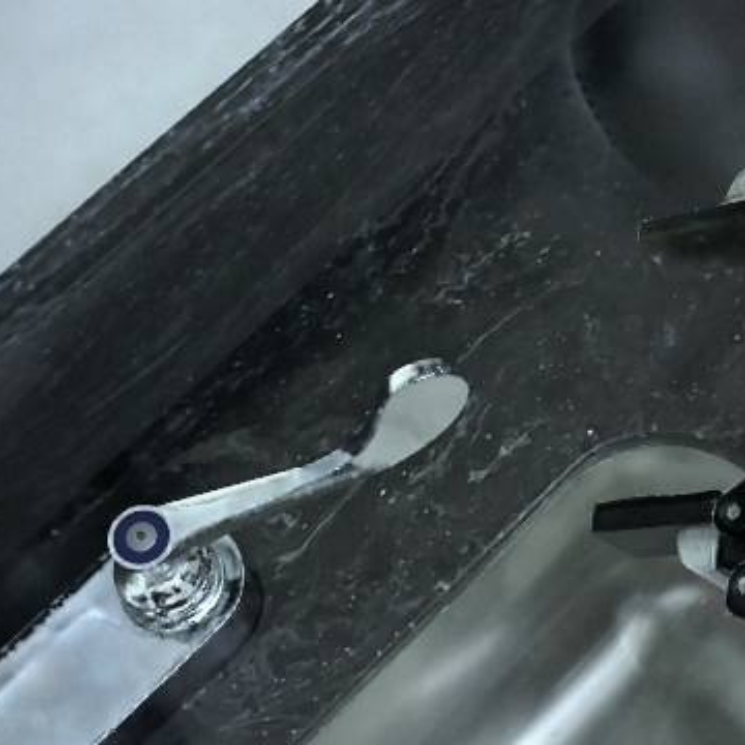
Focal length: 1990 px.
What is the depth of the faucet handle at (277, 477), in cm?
58.8
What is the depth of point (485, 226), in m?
0.69
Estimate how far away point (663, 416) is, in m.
0.66
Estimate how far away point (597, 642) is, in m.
0.77
